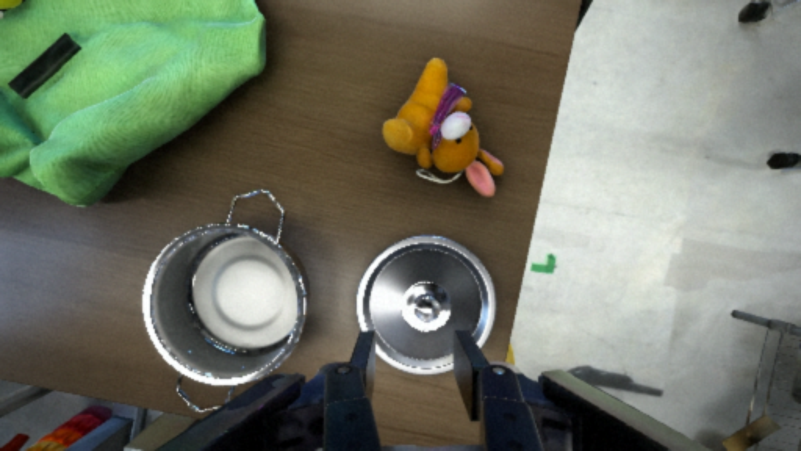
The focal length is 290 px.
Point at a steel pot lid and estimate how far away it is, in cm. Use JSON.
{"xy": [416, 292], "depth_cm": 20.1}
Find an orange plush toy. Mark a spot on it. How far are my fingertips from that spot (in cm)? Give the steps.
Where the fingertips would meet: pixel (414, 351), depth ~ 14.4 cm
Orange plush toy: pixel (415, 119), depth ~ 17.3 cm
Ahead = object depth - fingertip depth = 17.3 - 14.4 = 2.9 cm
Right of the fingertips ~ 0.2 cm
Down from the fingertips ~ -12.6 cm
Straight-line distance = sqrt(ahead**2 + right**2 + down**2) = sqrt(2.9**2 + 0.2**2 + (-12.6)**2) = 12.9 cm
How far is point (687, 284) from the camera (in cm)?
91.2
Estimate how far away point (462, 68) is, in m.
0.203
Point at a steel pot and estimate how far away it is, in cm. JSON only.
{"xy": [205, 304], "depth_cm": 20.6}
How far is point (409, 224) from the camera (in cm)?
20.5
